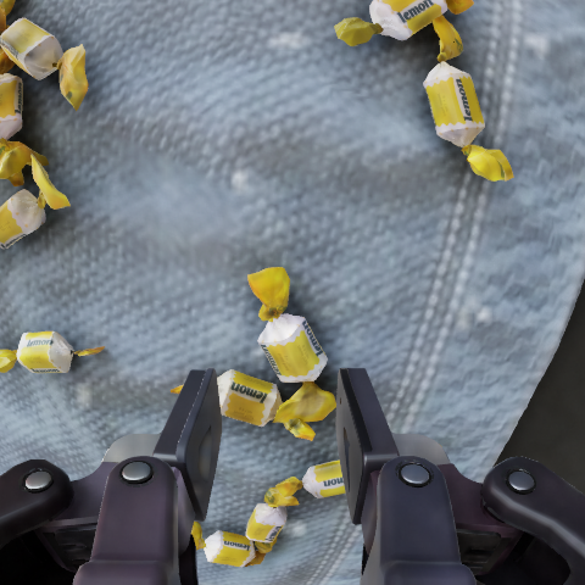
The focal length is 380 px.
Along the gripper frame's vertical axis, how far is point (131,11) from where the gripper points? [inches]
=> Move 4.7in up.
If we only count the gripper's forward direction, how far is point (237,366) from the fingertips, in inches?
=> 1.1in along the approach axis.
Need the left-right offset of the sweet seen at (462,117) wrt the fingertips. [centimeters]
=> 5.2cm to the right.
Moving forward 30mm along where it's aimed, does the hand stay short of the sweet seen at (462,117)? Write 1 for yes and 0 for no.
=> 0
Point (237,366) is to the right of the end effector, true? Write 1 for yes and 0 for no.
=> 0
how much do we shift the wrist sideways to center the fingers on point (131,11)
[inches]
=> I'd say 1.9in to the left.
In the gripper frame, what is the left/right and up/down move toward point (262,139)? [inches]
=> It's 0.2in to the left and 2.8in up.
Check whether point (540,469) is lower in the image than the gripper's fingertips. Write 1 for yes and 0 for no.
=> 1.
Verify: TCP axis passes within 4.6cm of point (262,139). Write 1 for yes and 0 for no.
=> 0
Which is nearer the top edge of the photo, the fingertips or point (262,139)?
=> Point (262,139) is nearer the top of the photo than the fingertips.
